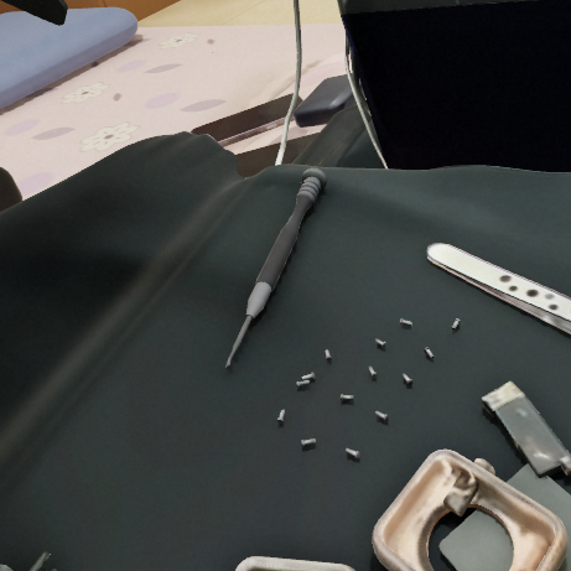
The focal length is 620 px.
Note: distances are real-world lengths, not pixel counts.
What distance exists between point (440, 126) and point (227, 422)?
0.690ft

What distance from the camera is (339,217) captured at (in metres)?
0.289

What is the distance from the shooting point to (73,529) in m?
0.205

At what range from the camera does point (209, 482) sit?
8.01 inches

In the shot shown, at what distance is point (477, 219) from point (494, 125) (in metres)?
0.090

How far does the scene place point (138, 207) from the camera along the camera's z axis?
0.403 metres

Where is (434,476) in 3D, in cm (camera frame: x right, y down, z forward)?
(4.1, 4.9, 18.0)

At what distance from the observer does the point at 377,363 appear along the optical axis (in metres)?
0.219

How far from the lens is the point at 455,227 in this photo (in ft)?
0.861

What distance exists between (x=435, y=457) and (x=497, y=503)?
1.8cm

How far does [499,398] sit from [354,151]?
346 millimetres

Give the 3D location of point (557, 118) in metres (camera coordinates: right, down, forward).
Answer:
(0.143, -0.087, 0.302)

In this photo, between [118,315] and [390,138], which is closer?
[118,315]

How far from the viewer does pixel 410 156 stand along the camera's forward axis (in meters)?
0.363

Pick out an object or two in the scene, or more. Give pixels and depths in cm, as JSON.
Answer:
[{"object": "curved metal tweezers", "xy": [540, 296], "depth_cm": 21.3}, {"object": "rose gold watch case", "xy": [460, 487], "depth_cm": 17.4}]

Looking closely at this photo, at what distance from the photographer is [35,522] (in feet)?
0.689
